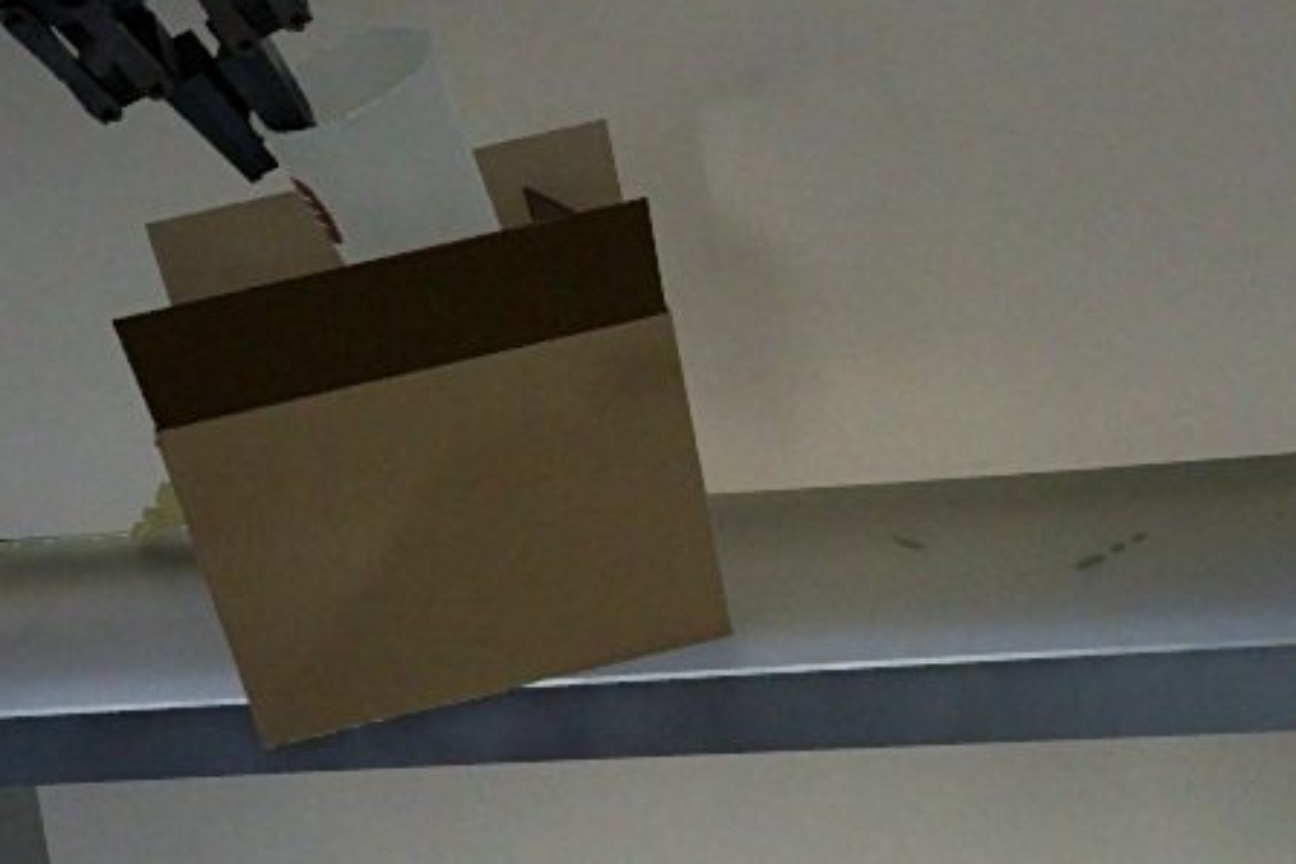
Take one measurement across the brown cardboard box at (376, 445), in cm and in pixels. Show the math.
Real size ≈ 19.1 cm
Edges: (173, 493), (684, 373)
Apparent size = √((684 - 173)² + (493 - 373)²) = 525 px
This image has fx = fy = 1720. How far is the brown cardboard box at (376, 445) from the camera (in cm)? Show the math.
Depth = focal length × real size / apparent size = 1720 × 19.1 / 525 = 62.6 cm
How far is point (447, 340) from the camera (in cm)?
61.5
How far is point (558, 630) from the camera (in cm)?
67.5
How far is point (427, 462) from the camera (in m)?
0.636
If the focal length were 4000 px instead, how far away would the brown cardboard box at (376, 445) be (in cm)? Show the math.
Depth = focal length × real size / apparent size = 4000 × 19.1 / 525 = 145.5 cm
